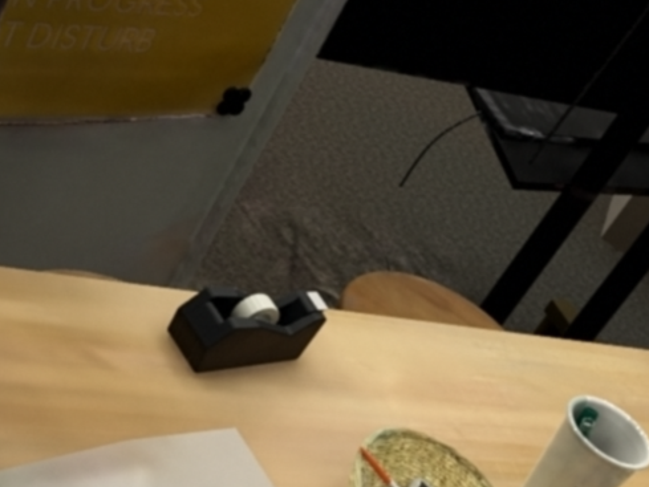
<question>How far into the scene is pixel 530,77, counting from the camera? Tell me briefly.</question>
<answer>Close to 2.84 m.</answer>
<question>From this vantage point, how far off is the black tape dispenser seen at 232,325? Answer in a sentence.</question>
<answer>The camera is 1.44 m from the black tape dispenser seen at 232,325.</answer>
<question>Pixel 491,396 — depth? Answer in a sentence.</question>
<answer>It's about 1.67 m away.</answer>
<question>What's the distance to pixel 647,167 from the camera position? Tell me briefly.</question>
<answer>3.20 m.</answer>
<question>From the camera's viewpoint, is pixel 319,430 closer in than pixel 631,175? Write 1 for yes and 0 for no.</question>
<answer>1</answer>
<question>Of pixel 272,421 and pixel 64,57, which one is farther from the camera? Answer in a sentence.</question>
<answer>Pixel 64,57, it's more distant.</answer>
